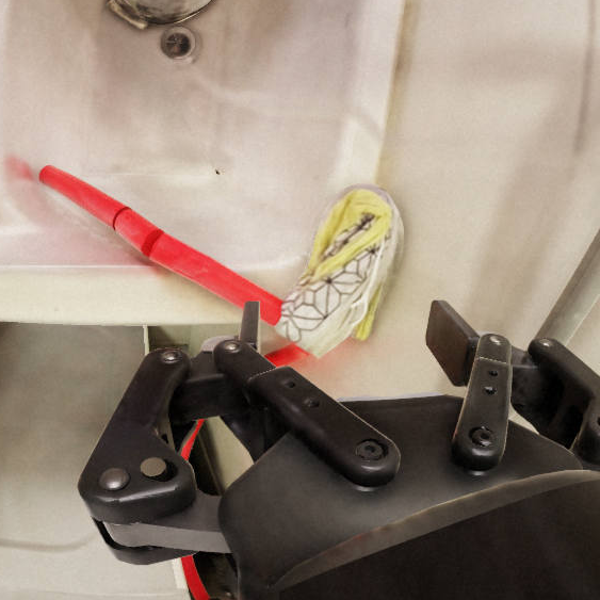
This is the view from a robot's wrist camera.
<question>Along the camera's optical axis, how much farther is the red hose near x=192, y=265 than the spot at pixel x=511, y=51, in centimetres? Just the number.</question>
<answer>7.4</answer>
<question>Find the depth of the spot at pixel x=144, y=410. Measure in centimetres. Just the number.</question>
<answer>8.4</answer>
<question>Looking at this photo, what's the depth of the spot at pixel x=495, y=463, in centimetres? Just the number.</question>
<answer>6.9</answer>
<question>What's the depth to the spot at pixel x=141, y=229, in centimetres? Just the number.</question>
<answer>23.4</answer>
<question>Please tell me the depth of the spot at pixel x=210, y=157 as seen from the camera. Measure in centimetres. Just the number.</question>
<answer>47.5</answer>
<question>Depth reading at the spot at pixel x=340, y=279, in centimetres? Just the number.</question>
<answer>25.4</answer>
<question>Find the distance between the spot at pixel x=317, y=571 and the camera. Measure in centimetres. Just the number.</question>
<answer>3.8</answer>
<question>Checking: how far is the red hose near x=192, y=265 from the spot at pixel x=317, y=571, in centimetres? Just the number.</question>
<answer>22.0</answer>
